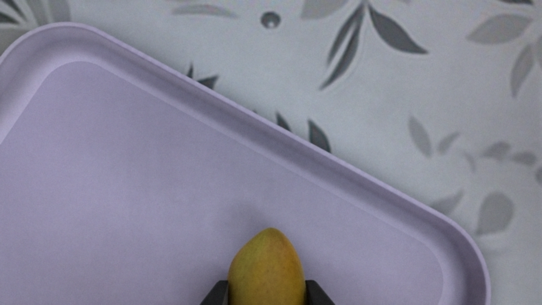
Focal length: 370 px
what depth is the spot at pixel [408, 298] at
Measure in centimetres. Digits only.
15.0
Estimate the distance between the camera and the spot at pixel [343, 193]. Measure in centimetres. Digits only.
15.6
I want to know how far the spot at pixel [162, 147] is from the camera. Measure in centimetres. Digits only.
15.9
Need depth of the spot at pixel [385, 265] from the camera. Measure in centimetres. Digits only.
15.2
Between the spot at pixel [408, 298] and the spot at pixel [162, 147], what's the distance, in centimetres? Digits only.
11.9
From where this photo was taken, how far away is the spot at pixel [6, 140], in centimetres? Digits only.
15.9
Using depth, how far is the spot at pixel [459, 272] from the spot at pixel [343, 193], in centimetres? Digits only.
5.6
